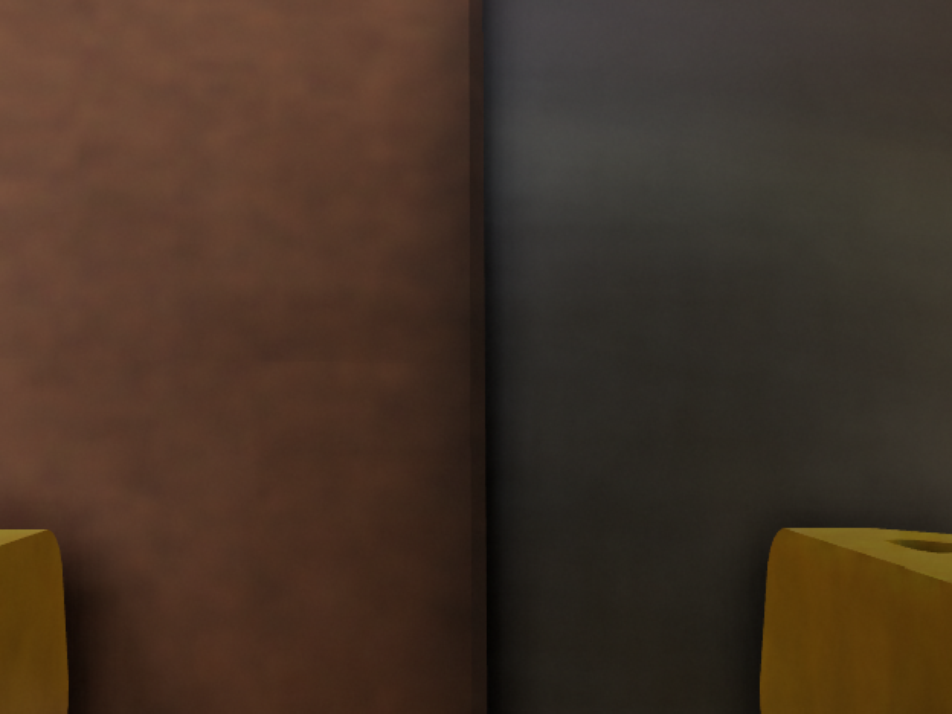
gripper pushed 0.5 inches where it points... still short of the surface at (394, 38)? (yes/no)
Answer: yes
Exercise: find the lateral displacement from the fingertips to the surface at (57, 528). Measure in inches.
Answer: left by 0.9 inches
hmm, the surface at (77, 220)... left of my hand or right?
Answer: left
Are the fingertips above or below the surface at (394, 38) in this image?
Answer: below
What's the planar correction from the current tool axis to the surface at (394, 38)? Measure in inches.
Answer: left by 0.0 inches, up by 1.2 inches
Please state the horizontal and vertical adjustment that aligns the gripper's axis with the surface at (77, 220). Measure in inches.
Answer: left by 0.9 inches, up by 0.8 inches
